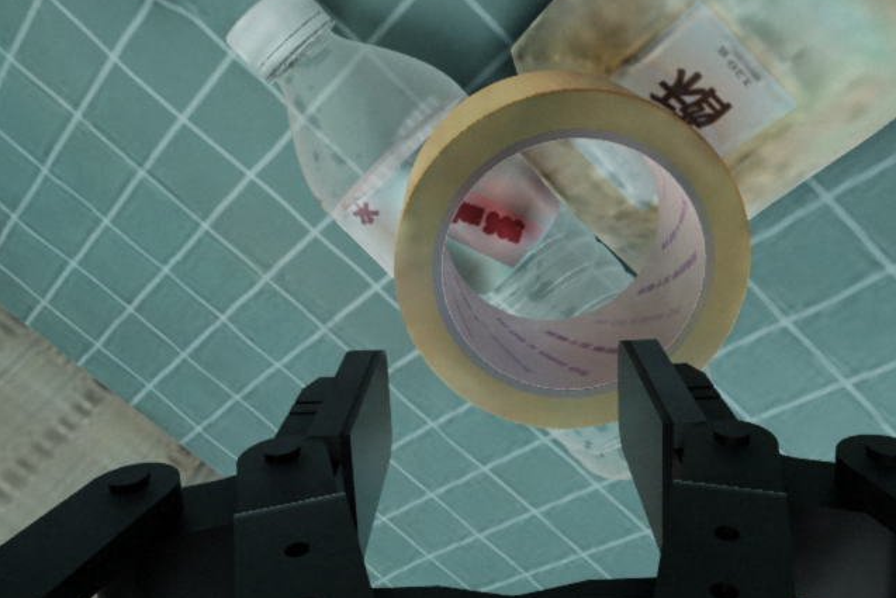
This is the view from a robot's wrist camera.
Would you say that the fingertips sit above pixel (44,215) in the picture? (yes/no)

no

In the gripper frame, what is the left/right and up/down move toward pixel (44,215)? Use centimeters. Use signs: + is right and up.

-23.6, -2.2

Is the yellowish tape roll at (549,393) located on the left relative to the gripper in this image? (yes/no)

no

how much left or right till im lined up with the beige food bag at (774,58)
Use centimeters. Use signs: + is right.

8.2

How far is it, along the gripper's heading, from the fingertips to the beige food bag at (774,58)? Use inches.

4.0

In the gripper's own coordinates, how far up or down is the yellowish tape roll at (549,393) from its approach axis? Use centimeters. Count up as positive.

-3.1

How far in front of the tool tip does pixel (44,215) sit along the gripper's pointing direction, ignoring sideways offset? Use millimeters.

276

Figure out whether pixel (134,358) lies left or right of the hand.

left

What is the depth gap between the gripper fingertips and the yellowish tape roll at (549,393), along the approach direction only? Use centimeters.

7.2

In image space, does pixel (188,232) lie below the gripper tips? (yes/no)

no

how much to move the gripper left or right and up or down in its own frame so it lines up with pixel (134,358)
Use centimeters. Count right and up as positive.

-20.9, -11.3

